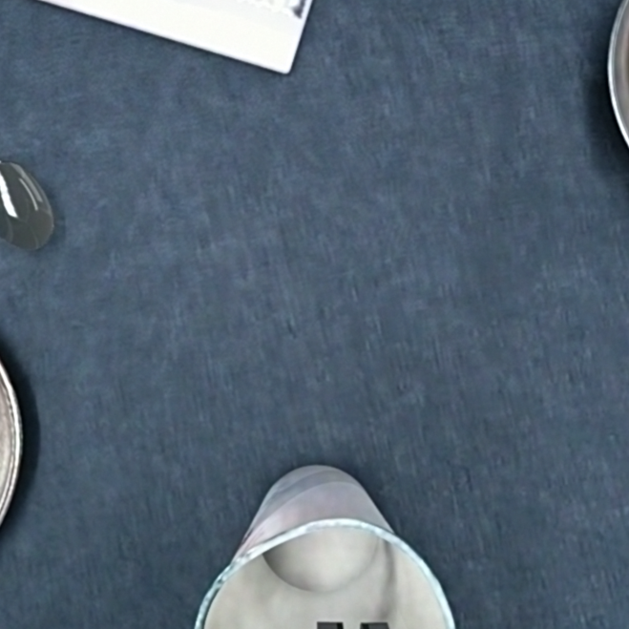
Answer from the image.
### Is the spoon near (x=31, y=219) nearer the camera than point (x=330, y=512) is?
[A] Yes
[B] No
B

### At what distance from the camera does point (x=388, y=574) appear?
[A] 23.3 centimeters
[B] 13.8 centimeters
A

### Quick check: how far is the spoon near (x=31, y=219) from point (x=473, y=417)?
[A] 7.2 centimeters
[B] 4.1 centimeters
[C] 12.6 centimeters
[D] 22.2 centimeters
D

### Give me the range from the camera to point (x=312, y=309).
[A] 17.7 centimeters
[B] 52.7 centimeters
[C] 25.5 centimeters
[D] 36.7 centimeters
C

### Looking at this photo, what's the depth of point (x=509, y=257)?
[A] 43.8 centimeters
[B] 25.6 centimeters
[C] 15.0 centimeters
B

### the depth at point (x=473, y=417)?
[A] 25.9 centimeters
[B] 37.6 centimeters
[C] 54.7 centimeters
A

